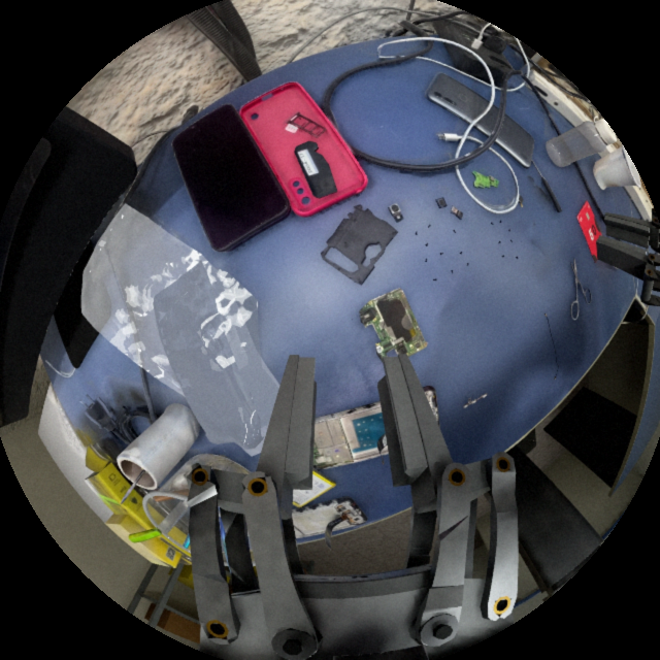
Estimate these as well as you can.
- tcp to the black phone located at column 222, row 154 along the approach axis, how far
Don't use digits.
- One hundred fifty-six millimetres.
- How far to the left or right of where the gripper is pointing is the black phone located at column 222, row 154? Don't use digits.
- One hundred thirteen millimetres left.
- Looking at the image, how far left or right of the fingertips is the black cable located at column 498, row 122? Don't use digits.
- One hundred sixty-one millimetres right.
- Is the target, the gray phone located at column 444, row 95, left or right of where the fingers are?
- Right.
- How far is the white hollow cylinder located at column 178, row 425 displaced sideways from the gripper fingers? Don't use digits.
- One hundred seventy-one millimetres left.
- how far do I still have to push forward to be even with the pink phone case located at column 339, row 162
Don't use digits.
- One hundred sixty-three millimetres.
